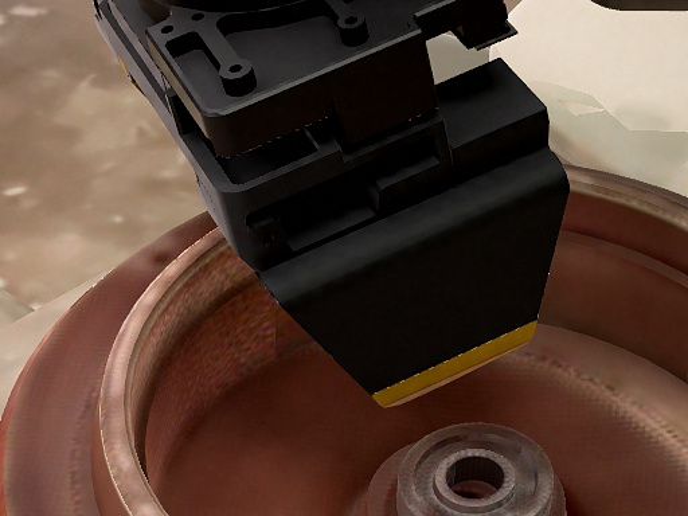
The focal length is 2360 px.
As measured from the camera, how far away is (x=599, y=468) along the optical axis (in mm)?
475

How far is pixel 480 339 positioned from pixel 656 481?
0.050 meters

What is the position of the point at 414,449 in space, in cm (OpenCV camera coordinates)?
(1.4, 3.7, 45.9)

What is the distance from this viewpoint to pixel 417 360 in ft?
1.474

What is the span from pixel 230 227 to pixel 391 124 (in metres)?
0.034

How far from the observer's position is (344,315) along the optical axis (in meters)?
0.435

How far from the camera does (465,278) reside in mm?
442

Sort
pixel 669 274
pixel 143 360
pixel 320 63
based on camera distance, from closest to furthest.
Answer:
pixel 320 63 < pixel 143 360 < pixel 669 274

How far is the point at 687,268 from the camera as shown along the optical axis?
0.476m

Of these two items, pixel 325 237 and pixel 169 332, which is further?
pixel 169 332

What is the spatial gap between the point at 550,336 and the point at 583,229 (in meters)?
0.027

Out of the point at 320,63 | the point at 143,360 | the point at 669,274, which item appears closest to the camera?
the point at 320,63

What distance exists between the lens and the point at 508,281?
1.466 ft

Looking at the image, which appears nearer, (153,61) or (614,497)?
(153,61)

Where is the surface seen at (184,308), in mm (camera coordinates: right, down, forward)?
(-31, 10, 464)

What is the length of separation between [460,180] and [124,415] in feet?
0.248

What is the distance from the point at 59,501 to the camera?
0.431m

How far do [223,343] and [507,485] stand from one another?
67mm

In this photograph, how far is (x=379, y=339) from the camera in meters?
0.442

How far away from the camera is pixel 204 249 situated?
46.6 centimetres

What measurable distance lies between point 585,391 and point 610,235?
1.30 inches

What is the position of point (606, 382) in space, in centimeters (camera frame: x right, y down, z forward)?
(5.5, 2.6, 49.0)
